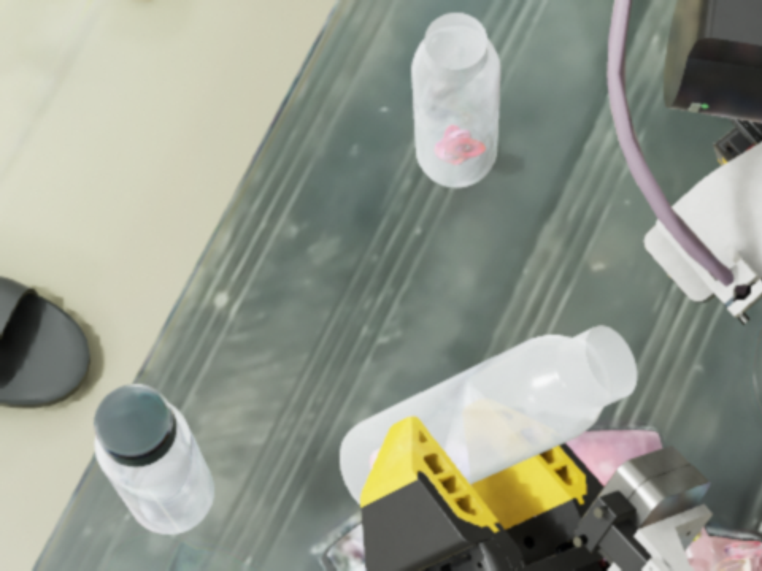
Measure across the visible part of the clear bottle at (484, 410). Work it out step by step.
Actual span ≈ 4.4 cm
Endpoints: (467, 369), (509, 466)
Span in the image = √((509 - 467)² + (466 - 369)²) = 106 px
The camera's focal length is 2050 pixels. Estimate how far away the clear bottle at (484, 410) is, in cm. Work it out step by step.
Depth = focal length × actual span / span in the image = 2050 × 4.4 / 106 = 85.1 cm
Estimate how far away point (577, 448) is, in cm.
107.3
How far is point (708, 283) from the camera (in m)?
0.93
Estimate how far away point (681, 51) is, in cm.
86.3
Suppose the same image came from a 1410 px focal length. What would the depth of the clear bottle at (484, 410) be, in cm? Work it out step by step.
Depth = focal length × actual span / span in the image = 1410 × 4.4 / 106 = 58.5 cm
